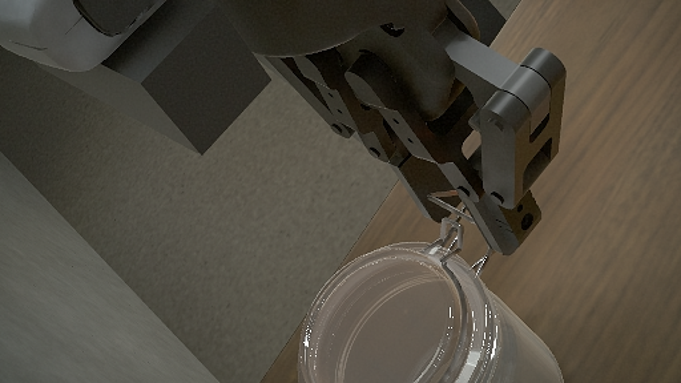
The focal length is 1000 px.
[INFO] camera-to-surface at (633, 21) distance: 47 centimeters
[INFO] camera-to-surface at (663, 39) distance: 46 centimeters
[INFO] camera-to-surface at (152, 200) distance: 214 centimeters
[INFO] camera-to-surface at (248, 158) distance: 201 centimeters
[INFO] camera-to-surface at (600, 138) distance: 45 centimeters
[INFO] camera-to-surface at (17, 200) distance: 215 centimeters
